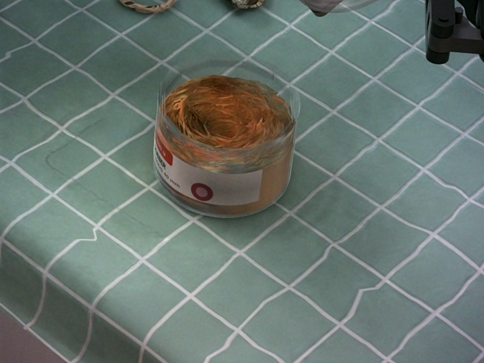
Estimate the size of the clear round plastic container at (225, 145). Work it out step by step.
Actual span ≈ 10.7 cm
Edges: (212, 216), (235, 52)
Span in the image = sqrt((235 - 212)^2 + (216 - 52)^2) = 166 px
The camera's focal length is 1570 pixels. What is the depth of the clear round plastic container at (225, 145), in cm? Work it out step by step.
Distance from the camera = focal length * actual span / span in the image = 1570 * 10.7 / 166 = 101.2 cm
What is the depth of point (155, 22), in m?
1.097
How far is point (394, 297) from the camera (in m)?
0.938
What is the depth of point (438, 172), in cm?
101.7
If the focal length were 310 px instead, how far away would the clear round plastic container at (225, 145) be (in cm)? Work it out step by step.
Distance from the camera = focal length * actual span / span in the image = 310 * 10.7 / 166 = 20.0 cm
